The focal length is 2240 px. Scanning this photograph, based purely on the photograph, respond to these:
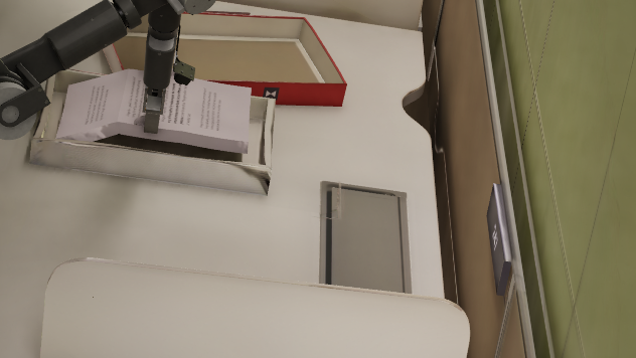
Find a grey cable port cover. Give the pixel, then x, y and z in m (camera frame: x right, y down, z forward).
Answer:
[323,245], at (0.008, 0.100, 3.366)

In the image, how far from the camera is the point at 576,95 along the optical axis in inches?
109.15

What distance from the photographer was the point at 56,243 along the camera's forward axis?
10.654ft

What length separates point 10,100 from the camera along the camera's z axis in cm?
301.6

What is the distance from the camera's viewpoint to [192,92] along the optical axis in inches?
142.08

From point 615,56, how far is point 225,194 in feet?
3.444

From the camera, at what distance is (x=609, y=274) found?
2.408 meters

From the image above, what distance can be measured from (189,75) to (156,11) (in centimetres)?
14.7

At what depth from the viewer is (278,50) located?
3.988 m

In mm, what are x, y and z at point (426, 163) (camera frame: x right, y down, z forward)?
(177, -26, 3678)

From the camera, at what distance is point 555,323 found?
8.811 feet

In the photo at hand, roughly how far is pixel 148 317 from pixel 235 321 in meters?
0.112

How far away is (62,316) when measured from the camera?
286.6 cm

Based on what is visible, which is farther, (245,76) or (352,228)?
(245,76)

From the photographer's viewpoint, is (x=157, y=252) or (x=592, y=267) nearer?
(x=592, y=267)

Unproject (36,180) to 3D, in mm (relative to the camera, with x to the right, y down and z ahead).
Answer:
(-427, 2, 3412)

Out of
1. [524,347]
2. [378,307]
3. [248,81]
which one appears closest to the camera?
[524,347]

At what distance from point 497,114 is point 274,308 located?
1.868 ft
